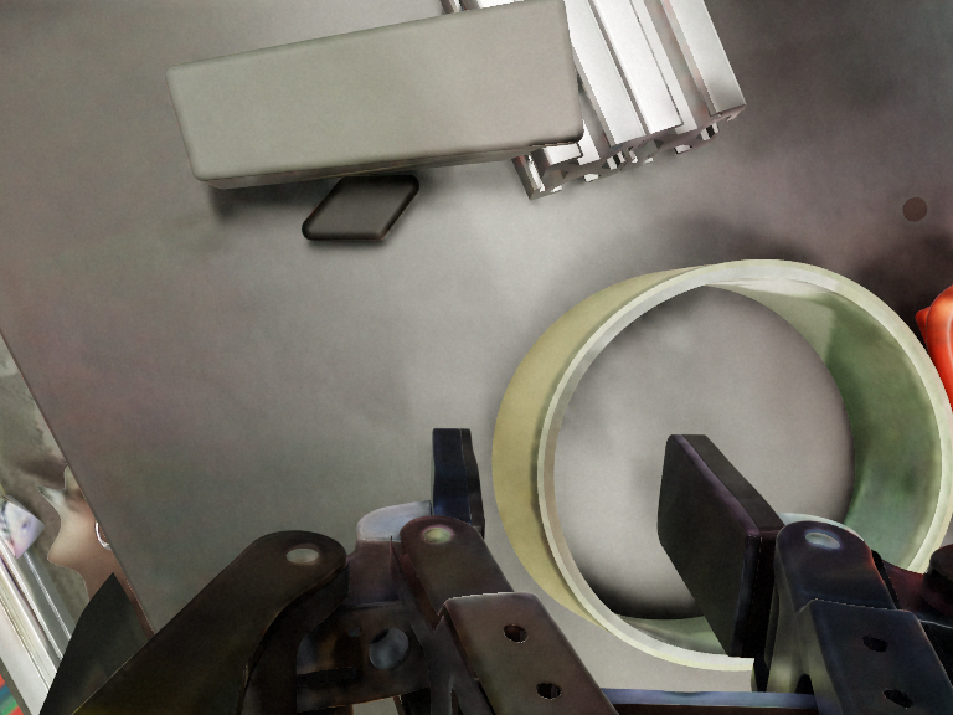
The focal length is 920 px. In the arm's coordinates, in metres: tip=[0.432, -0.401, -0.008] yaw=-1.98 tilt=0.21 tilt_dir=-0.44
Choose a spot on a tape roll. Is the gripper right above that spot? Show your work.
Tape roll: at (895, 476)
Going straight down, the gripper lands at: (536, 443)
Gap right in the picture ≈ 0.072 m
Gap up in the picture ≈ -0.003 m
Picture right, in the arm's axes = (cos(yaw), sin(yaw)) = (cos(-1.98), sin(-1.98)) = (-0.398, -0.917)
Picture up, in the arm's axes = (-sin(yaw), cos(yaw)) = (0.917, -0.398)
Move = gap right × picture right + gap up × picture up = 0.072 × (-0.398, -0.917) + (-0.003) × (0.917, -0.398) = (-0.031, -0.065) m
Goal = tip + move = (0.432, -0.401) + (-0.031, -0.065) = (0.401, -0.466) m
Distance to move = √((-0.031)² + (-0.065)²) = 0.072 m
Lined up (within 0.02 m)? 0.072 ≥ 0.02, so no
